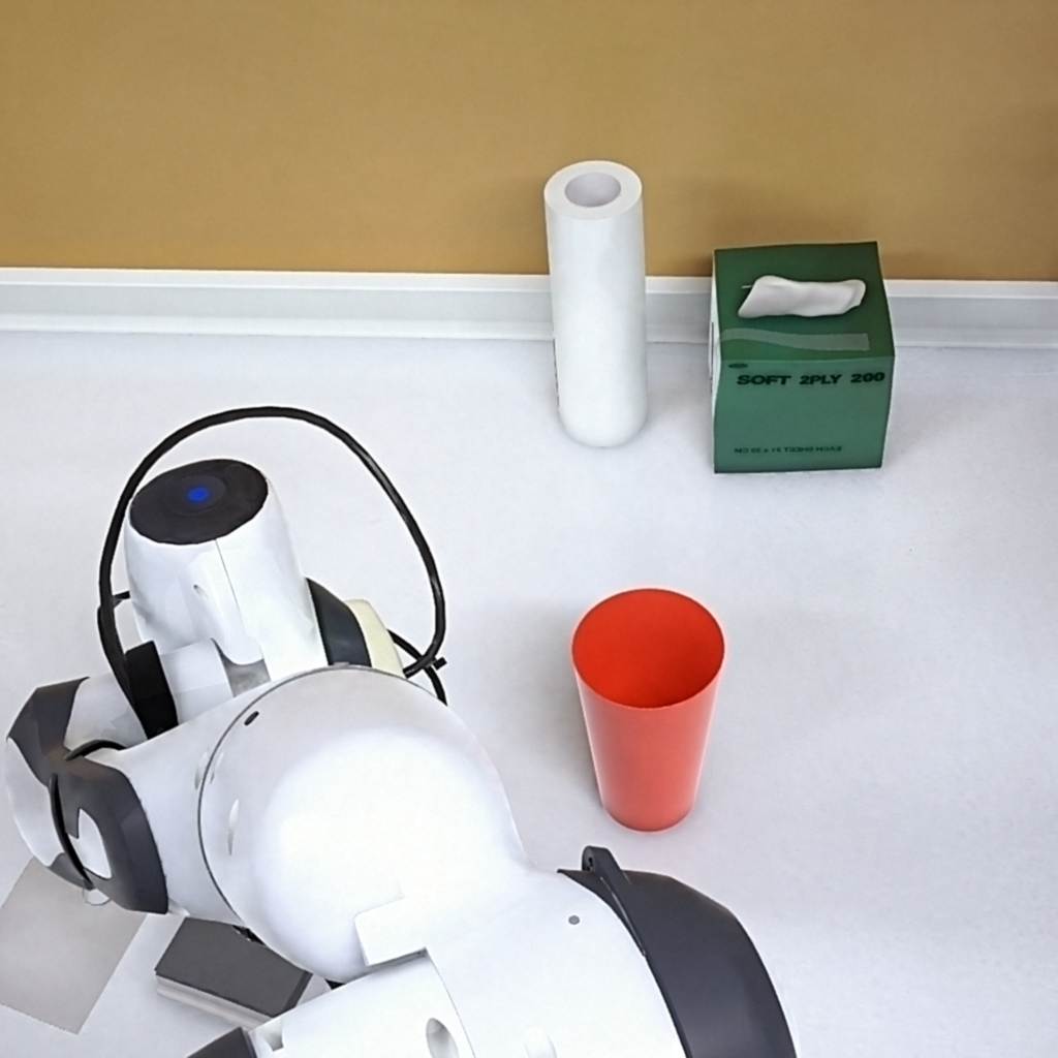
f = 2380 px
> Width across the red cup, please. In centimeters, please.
Roughly 8 centimetres.
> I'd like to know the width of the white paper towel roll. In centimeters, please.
Roughly 6 centimetres.
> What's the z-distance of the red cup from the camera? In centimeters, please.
Roughly 144 centimetres.
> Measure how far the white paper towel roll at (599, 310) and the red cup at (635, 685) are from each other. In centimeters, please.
Roughly 26 centimetres.
